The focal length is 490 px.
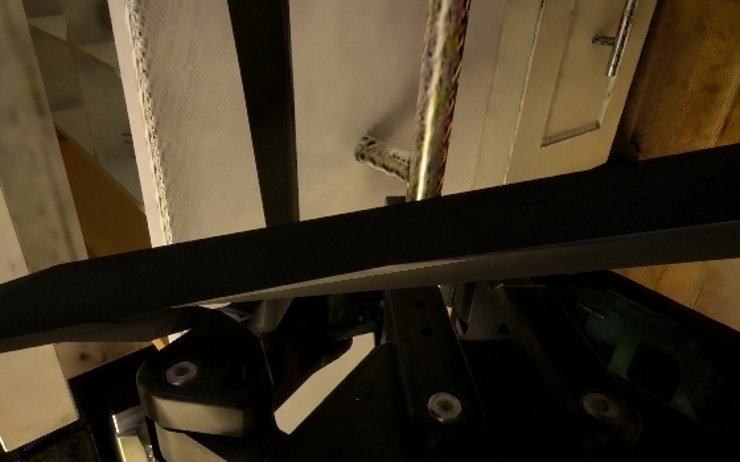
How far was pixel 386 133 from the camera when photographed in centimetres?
18.4

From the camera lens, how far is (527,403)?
0.087 m

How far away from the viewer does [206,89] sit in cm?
13.0

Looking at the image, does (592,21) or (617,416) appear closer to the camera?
(617,416)

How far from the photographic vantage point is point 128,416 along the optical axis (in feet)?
1.026

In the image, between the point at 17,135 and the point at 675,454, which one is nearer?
the point at 675,454

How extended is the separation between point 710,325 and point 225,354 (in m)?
0.103

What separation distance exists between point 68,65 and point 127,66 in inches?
19.72

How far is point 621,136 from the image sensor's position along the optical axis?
0.853 m

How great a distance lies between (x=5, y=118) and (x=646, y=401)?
0.294 metres

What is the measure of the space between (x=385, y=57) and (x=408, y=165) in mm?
40

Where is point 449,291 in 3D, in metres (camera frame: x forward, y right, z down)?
(0.146, 0.024, 0.018)

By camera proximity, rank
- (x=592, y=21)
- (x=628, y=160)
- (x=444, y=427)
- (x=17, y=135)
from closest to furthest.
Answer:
(x=444, y=427)
(x=17, y=135)
(x=592, y=21)
(x=628, y=160)

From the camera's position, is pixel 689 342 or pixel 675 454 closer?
pixel 675 454

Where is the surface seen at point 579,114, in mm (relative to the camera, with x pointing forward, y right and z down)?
(651, 277, -154)

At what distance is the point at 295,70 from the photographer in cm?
14.6

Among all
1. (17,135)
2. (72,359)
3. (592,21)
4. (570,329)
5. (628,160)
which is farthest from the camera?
(628,160)

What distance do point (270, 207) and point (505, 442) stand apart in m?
0.056

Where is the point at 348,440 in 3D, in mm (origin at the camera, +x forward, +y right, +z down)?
(77, -4, 33)

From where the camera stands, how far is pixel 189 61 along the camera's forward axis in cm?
12.4

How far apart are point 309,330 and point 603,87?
67.0 cm

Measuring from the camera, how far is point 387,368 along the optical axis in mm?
92

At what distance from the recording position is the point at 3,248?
233mm
